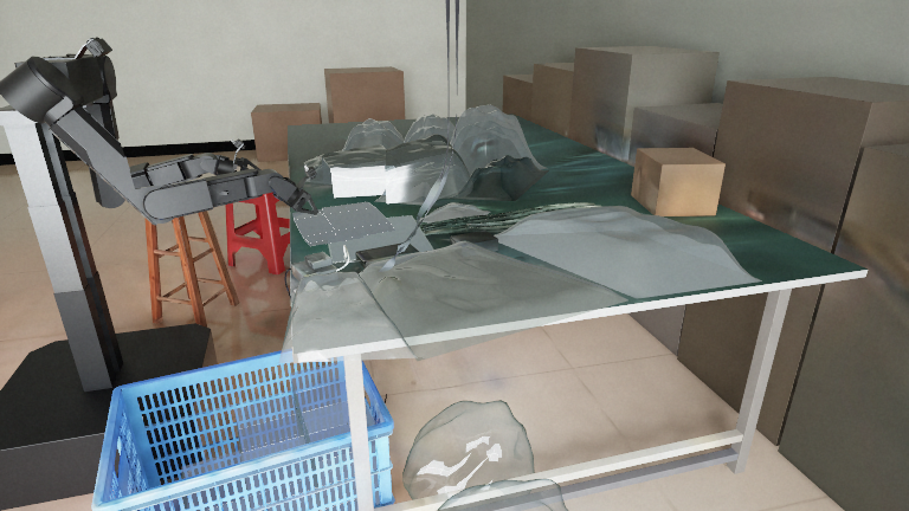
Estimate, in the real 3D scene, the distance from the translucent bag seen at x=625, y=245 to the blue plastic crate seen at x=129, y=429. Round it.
Looks like 5 feet.
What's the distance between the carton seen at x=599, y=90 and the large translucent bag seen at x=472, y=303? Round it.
approx 6 feet
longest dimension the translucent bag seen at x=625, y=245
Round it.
around 2 feet
